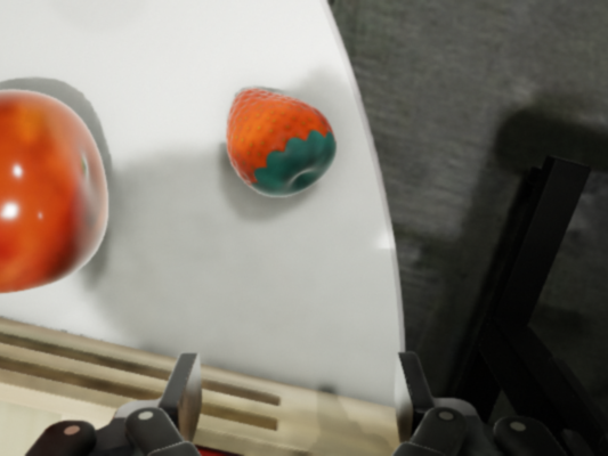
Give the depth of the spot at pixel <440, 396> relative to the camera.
1.126 m
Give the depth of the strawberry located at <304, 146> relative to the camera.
0.231 m
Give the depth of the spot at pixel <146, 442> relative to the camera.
0.154 m
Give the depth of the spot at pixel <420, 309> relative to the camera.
1.081 m
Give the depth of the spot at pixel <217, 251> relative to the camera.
0.284 m
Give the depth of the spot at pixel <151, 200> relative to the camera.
0.278 m
